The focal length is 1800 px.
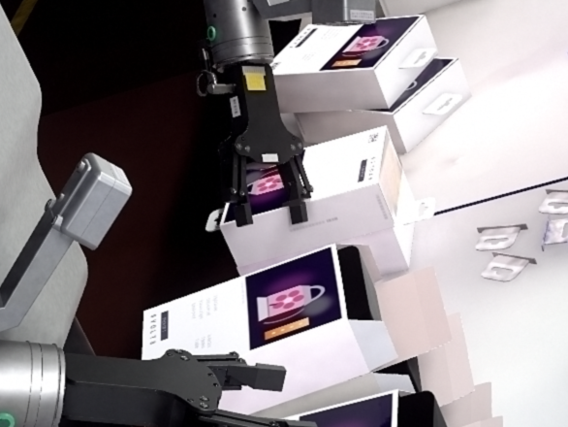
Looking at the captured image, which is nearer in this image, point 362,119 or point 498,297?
point 498,297

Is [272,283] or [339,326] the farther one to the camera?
[272,283]

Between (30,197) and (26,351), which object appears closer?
(26,351)

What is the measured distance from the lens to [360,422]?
50.11 inches

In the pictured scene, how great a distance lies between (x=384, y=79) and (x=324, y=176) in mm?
226

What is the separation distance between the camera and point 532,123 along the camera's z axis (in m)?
1.889

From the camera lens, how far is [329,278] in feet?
4.467

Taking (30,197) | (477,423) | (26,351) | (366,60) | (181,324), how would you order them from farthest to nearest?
1. (366,60)
2. (30,197)
3. (181,324)
4. (477,423)
5. (26,351)

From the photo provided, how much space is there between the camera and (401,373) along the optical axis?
1.323 metres

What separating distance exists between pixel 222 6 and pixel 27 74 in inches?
7.67

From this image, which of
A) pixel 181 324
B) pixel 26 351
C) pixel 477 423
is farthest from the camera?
pixel 181 324

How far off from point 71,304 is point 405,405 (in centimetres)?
43.3

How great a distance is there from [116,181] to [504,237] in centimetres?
75.3

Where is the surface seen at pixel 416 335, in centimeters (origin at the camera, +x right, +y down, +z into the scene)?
(9.9, 9.1, 133.7)

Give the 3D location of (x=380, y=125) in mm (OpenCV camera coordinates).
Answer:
(104, -95, 1939)

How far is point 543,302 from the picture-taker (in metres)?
1.593

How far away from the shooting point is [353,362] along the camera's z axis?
131.4 centimetres

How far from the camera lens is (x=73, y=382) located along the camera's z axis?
3.445 ft

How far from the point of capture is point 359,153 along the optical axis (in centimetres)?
174.9

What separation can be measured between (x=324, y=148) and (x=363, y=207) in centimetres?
11.3

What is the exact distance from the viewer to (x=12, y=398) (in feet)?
3.399

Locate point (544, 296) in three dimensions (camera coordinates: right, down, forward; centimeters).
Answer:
(23.2, 7.4, 160.1)

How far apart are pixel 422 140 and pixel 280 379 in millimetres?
838
